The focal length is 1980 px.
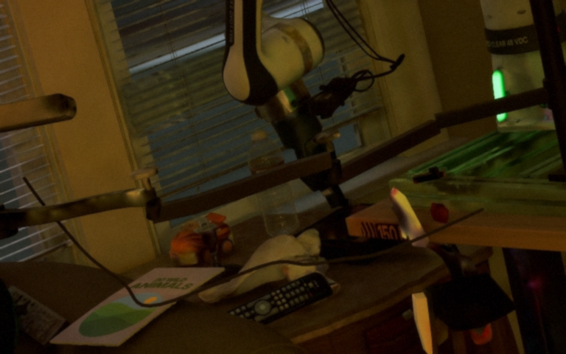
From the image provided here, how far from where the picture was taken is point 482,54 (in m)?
4.140

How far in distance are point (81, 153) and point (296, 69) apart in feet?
1.977

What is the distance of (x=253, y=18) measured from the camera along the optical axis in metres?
3.102

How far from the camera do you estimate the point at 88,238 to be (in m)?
3.657

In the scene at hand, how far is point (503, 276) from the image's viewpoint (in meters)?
4.231

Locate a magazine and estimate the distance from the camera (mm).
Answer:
(121,313), 2857 mm

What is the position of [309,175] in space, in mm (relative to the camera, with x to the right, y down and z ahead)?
(45, -2, 3292)

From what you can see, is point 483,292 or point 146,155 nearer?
point 483,292

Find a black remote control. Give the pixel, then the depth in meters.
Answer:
(278, 301), 3.088 meters

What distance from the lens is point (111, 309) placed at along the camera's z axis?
2.887 metres

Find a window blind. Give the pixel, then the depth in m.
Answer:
(141, 96), 3.705 m

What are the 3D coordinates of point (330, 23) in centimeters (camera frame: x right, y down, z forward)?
(9.4, -30.4, 391.9)

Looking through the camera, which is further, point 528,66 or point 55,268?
point 55,268

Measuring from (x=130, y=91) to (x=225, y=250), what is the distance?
1.226ft

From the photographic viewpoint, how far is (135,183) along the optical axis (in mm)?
3712

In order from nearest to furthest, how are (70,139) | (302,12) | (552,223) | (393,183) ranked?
1. (552,223)
2. (393,183)
3. (70,139)
4. (302,12)

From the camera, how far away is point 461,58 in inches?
161.90

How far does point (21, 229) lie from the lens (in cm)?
361.7

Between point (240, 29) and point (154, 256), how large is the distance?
2.451 feet

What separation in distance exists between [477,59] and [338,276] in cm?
100.7
